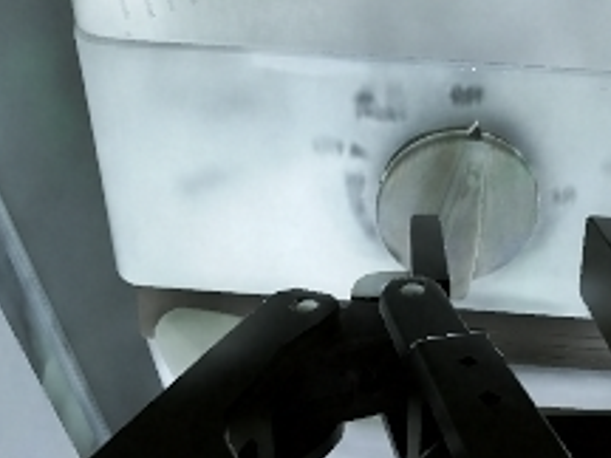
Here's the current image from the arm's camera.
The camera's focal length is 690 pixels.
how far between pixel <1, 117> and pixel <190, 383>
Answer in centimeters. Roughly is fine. Roughly 17 cm in a straight line.
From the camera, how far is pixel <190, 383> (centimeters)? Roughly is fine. Around 10 cm.
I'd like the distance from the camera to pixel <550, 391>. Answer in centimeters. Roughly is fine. Roughly 26 cm.
